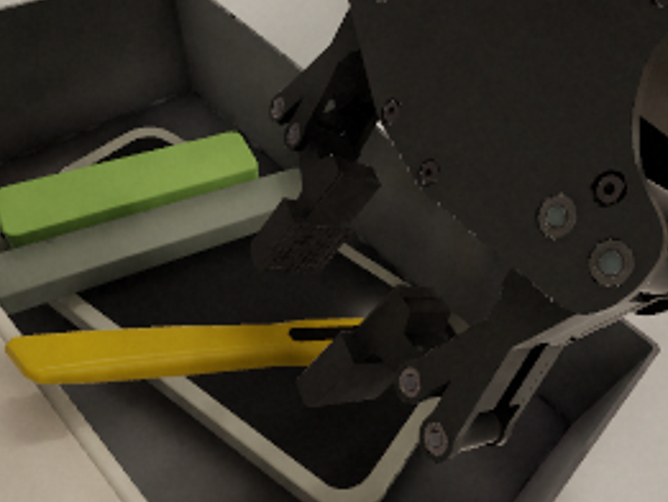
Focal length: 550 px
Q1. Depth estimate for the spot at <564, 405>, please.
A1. approximately 178 mm

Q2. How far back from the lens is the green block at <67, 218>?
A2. approximately 192 mm

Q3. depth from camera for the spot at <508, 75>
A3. approximately 80 mm

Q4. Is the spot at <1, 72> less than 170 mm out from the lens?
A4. no

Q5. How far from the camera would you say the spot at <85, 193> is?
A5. approximately 198 mm

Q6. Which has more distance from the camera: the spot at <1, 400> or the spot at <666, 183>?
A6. the spot at <1, 400>

